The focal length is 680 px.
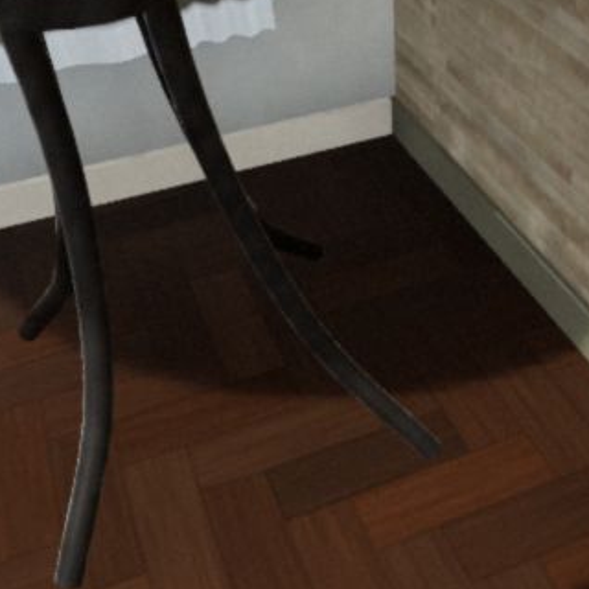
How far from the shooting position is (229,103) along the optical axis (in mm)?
1141

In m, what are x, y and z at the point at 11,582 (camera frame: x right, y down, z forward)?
(-0.269, 0.280, 0.656)

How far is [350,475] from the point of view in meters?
0.697

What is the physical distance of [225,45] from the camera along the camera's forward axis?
3.589 ft

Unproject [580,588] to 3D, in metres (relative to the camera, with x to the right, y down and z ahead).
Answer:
(0.266, 0.269, 0.559)

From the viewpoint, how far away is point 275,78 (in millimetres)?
1139

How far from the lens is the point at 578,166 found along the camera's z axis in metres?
0.744

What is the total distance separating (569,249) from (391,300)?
0.767 feet

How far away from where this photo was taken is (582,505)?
62.7 centimetres

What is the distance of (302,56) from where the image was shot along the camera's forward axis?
113.3 cm

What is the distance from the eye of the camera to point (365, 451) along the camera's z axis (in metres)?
0.719

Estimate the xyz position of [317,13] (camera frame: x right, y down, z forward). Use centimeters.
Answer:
(4.7, -38.2, 110.6)

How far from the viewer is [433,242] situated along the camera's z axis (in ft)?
3.257
